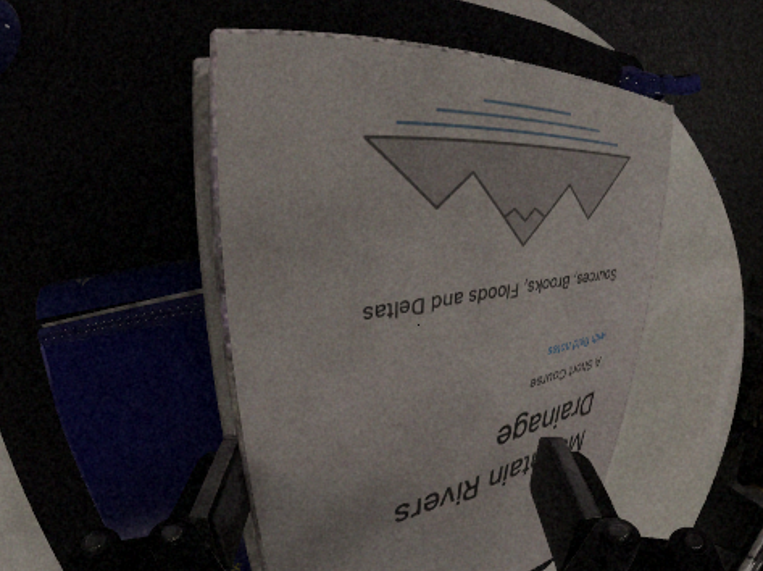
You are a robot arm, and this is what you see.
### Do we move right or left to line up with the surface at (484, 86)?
right

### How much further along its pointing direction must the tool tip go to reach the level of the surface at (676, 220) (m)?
0.206

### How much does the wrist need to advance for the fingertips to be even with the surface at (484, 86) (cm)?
1.5

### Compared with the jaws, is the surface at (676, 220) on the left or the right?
right

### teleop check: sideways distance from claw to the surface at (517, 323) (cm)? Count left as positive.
-4.2

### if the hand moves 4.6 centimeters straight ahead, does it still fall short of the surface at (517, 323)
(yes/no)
no

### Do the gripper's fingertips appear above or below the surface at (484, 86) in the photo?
below

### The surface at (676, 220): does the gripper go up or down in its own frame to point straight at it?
up

